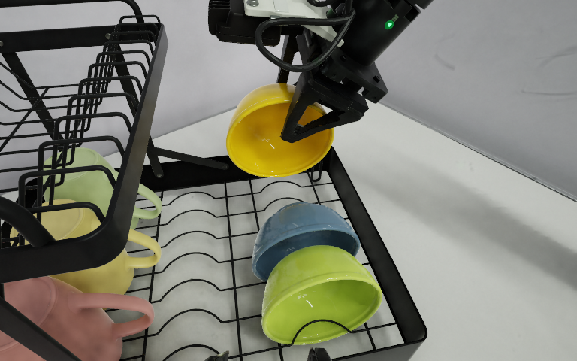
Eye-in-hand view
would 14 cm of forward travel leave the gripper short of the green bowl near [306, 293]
Yes.

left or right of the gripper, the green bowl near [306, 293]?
I'm going with right.

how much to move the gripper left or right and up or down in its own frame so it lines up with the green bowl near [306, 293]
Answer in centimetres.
Go 3.7 cm to the right and 16.6 cm down.

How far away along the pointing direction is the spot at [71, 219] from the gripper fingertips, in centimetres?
19.1 cm from the fingertips.

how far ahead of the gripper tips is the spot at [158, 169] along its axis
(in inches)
13.4 in more.

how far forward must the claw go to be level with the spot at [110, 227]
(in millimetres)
About 47 mm along the axis.

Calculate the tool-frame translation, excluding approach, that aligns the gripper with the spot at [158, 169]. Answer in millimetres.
The alignment correction needed for the spot at [158, 169] in the gripper frame is 149 mm to the left and 76 mm down.

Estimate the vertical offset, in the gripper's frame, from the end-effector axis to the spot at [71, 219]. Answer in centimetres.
The TCP, moving up or down in the end effector's frame to center on the spot at [71, 219], needs to go 6.3 cm down.

